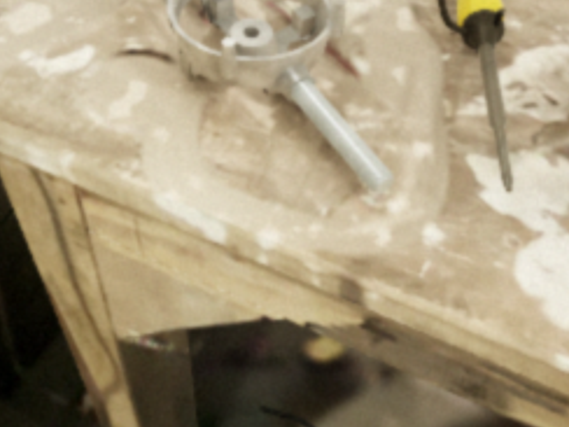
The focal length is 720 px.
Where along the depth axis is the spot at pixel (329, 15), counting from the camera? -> 354mm.
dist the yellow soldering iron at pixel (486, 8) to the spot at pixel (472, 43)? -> 19mm.
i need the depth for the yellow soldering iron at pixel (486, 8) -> 377mm.
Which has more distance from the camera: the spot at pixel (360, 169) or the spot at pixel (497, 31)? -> The spot at pixel (497, 31).
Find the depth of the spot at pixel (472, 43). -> 378mm.
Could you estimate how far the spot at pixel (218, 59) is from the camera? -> 328mm.
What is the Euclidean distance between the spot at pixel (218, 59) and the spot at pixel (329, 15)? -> 64mm.
